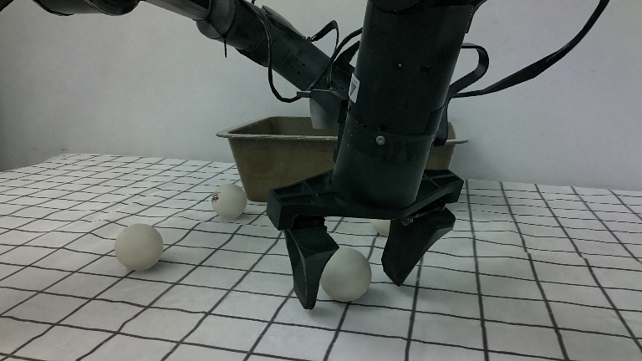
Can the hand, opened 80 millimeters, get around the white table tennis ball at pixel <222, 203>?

Yes

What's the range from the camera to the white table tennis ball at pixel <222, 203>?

~571 millimeters

